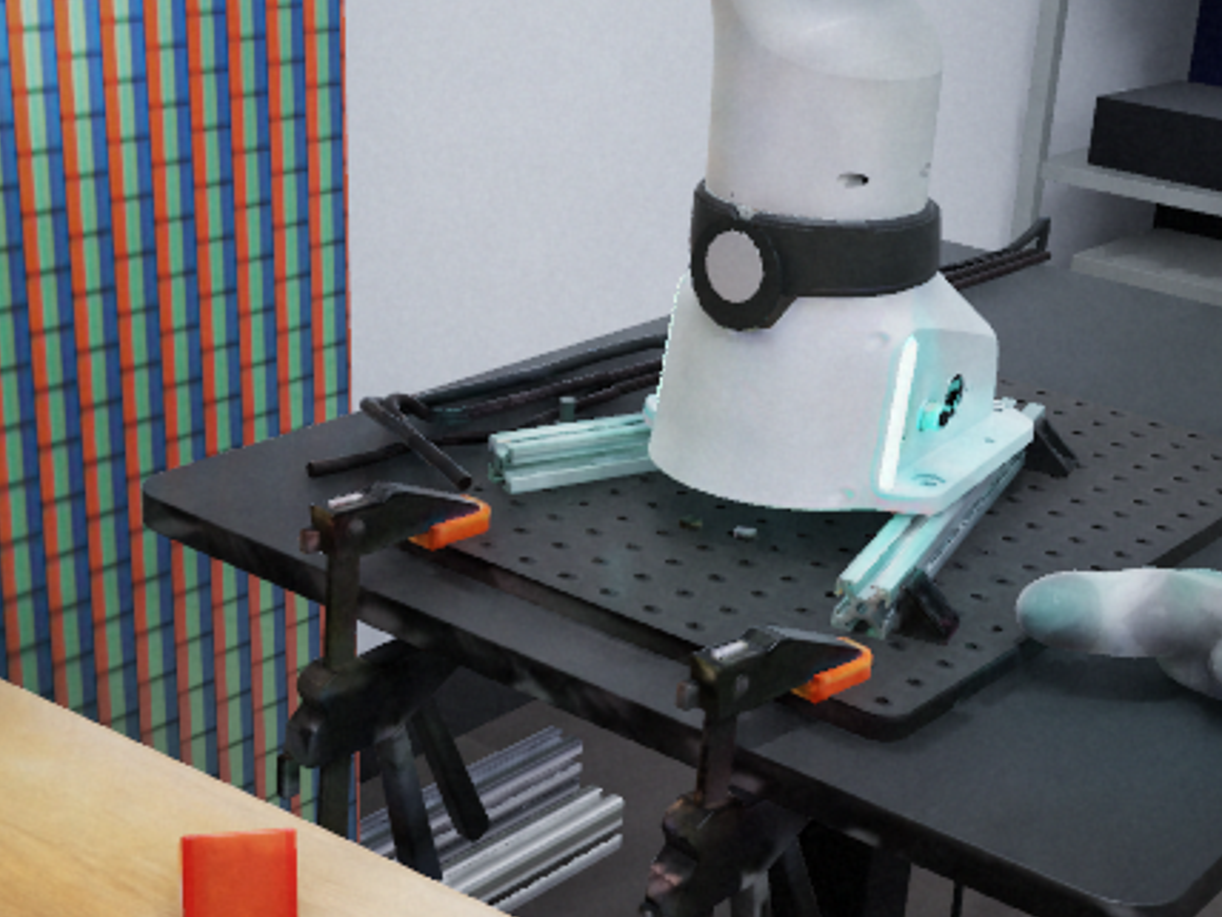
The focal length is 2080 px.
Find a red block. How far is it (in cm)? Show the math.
Location: (215, 869)
Edge pixels: (180, 893), (296, 887)
Span in the image = √((296 - 180)² + (893 - 887)²) = 116 px
Real span ≈ 3.8 cm
Distance = focal length · real span / span in the image = 2080 · 3.8 / 116 = 68.1 cm
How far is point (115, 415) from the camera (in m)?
1.630
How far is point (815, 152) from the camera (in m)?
0.965
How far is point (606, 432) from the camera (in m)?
1.102
